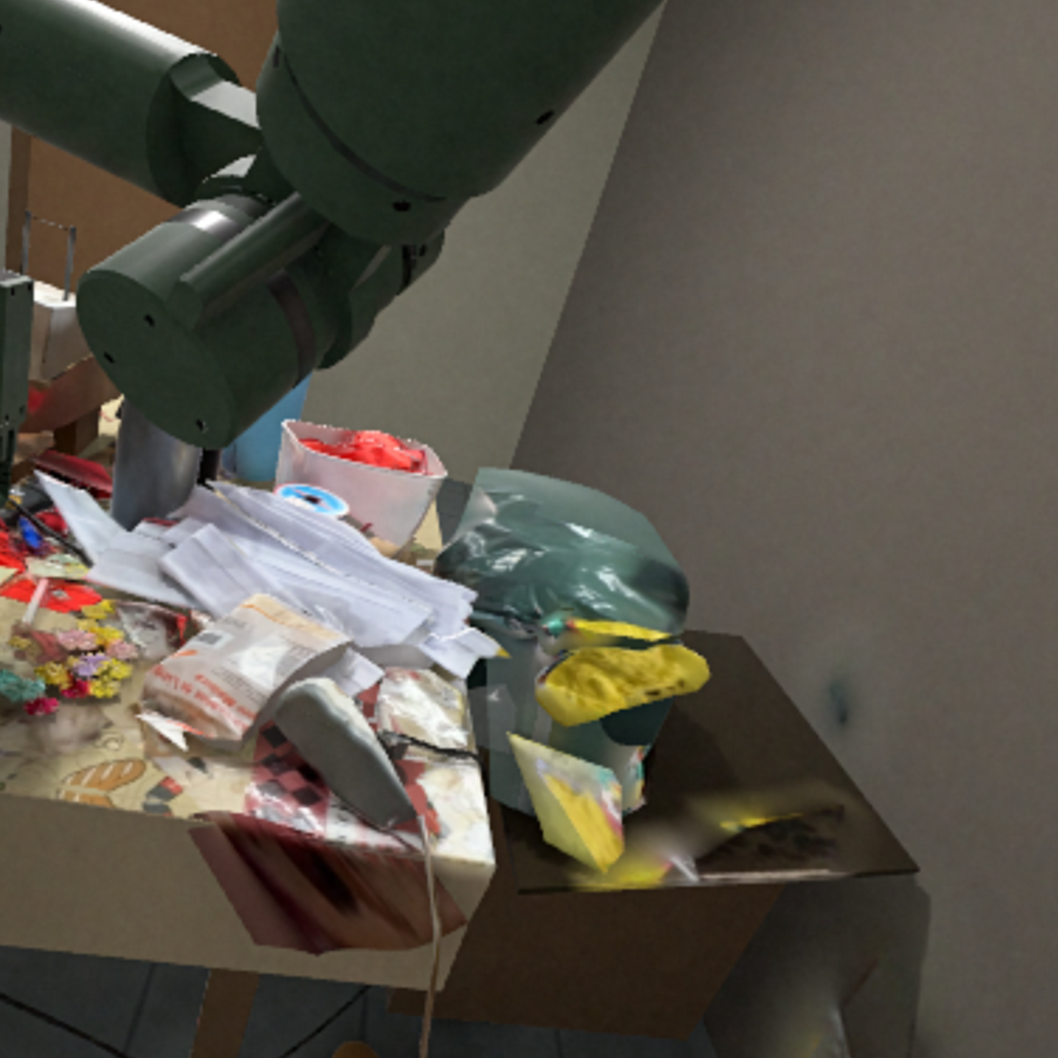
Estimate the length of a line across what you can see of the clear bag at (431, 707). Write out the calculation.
Actual size ≈ 11.6 cm
Edge pixels: (377, 698), (514, 723)
Apparent size = sqrt((514 - 377)^2 + (723 - 698)^2) = 139 px
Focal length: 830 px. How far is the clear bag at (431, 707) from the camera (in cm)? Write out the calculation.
Depth = focal length * actual size / apparent size = 830 * 11.6 / 139 = 69.3 cm
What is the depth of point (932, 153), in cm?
143.7
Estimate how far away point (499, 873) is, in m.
1.222
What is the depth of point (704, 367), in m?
2.124
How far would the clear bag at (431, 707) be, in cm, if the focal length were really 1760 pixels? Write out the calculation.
Depth = focal length * actual size / apparent size = 1760 * 11.6 / 139 = 146.9 cm
